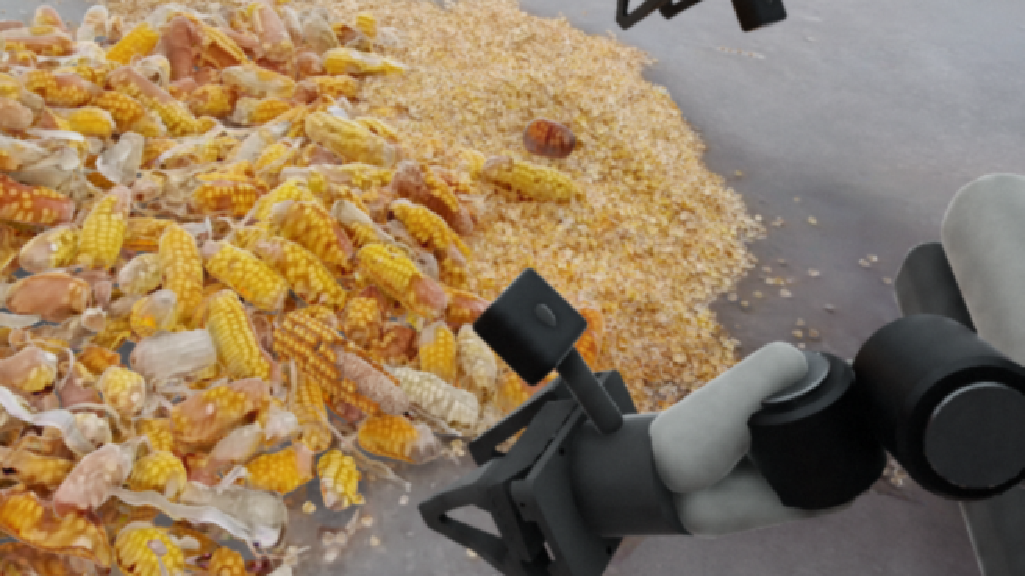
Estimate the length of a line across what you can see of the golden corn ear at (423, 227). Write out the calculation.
Real span ≈ 8.3 cm
Endpoints: (390, 203), (468, 259)
Apparent span = √((468 - 390)² + (259 - 203)²) = 96 px
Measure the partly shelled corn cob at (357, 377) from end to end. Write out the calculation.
Real span ≈ 11.4 cm
Endpoints: (281, 326), (406, 411)
Apparent span = √((406 - 281)² + (411 - 326)²) = 151 px
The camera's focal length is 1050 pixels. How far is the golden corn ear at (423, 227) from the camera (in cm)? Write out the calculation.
Depth = focal length × real span / apparent span = 1050 × 8.3 / 96 = 90.8 cm
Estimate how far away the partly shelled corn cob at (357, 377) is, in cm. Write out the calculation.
Depth = focal length × real span / apparent span = 1050 × 11.4 / 151 = 79.3 cm
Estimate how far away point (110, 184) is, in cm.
96.1
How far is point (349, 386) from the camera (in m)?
0.735
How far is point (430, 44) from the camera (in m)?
1.286
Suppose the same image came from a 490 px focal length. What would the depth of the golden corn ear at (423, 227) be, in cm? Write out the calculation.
Depth = focal length × real span / apparent span = 490 × 8.3 / 96 = 42.4 cm
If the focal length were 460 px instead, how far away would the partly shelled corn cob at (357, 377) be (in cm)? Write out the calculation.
Depth = focal length × real span / apparent span = 460 × 11.4 / 151 = 34.7 cm
